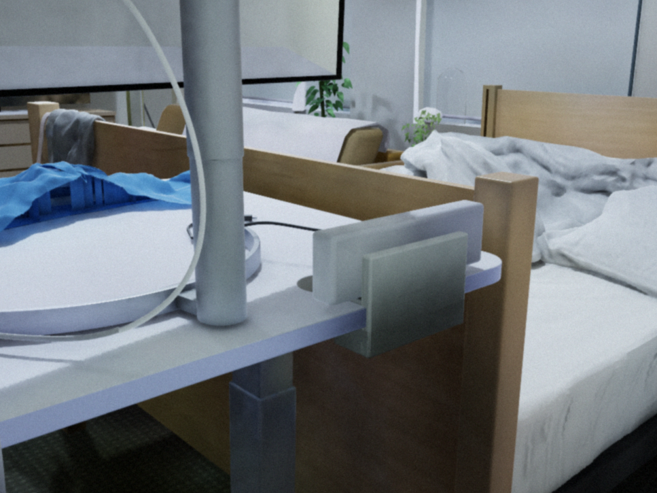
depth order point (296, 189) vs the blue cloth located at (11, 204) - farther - point (296, 189)
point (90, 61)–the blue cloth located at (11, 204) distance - 38.7 cm
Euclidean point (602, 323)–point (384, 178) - 64.2 cm
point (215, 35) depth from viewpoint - 54.4 cm
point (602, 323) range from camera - 142.3 cm
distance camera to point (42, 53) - 55.2 cm
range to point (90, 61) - 59.2 cm
